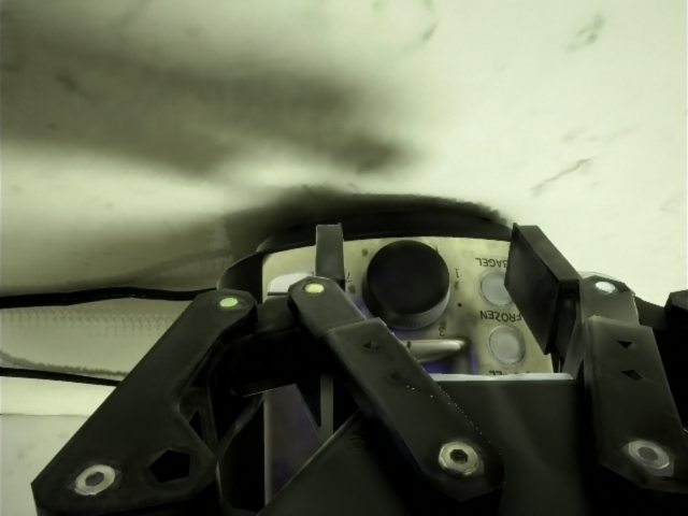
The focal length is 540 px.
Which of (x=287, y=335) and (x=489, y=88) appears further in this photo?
(x=489, y=88)

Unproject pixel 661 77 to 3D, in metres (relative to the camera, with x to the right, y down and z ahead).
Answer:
(0.091, -0.052, 0.156)

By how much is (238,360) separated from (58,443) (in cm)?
55.9

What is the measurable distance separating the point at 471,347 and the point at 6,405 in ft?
1.714

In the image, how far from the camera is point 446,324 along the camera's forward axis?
180 mm

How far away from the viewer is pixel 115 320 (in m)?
0.323

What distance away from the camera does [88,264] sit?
0.829 ft

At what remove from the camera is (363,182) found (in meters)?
0.199

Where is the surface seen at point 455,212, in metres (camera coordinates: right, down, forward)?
(0.045, -0.019, 0.221)

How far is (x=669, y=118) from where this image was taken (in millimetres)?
172

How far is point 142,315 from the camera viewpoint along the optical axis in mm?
316

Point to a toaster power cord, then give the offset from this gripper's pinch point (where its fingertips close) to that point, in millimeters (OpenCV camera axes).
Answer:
(66,301), offset (-167, 25, 107)

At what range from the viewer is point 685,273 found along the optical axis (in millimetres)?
289

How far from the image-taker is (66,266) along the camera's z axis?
25.3 cm

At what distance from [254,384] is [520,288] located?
0.271 ft

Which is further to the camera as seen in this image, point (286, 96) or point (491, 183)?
point (491, 183)

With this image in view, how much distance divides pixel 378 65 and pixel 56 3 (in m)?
0.080

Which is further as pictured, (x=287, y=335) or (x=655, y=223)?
(x=655, y=223)
